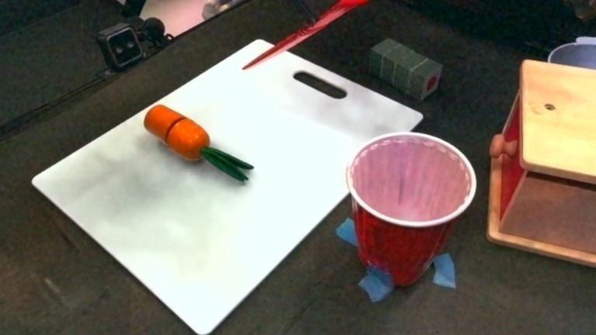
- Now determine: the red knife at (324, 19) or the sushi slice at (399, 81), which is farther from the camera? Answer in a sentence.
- Of the red knife at (324, 19) and the sushi slice at (399, 81), the one with the larger depth is the sushi slice.
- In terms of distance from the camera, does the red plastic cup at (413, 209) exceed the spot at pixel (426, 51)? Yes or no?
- No
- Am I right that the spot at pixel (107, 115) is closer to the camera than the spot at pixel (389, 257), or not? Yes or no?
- No
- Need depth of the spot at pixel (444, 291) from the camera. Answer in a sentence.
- Relative to the camera, the spot at pixel (444, 291) sits at a depth of 41.4cm.
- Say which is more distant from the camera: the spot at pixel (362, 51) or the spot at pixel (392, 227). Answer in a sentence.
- Of the spot at pixel (362, 51) and the spot at pixel (392, 227), the one with the larger depth is the spot at pixel (362, 51).
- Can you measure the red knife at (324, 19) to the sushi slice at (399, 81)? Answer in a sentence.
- From the red knife at (324, 19) to the sushi slice at (399, 81) it is 29.7cm.
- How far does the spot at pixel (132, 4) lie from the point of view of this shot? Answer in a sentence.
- From the look of it, the spot at pixel (132, 4) is 108.4cm from the camera.
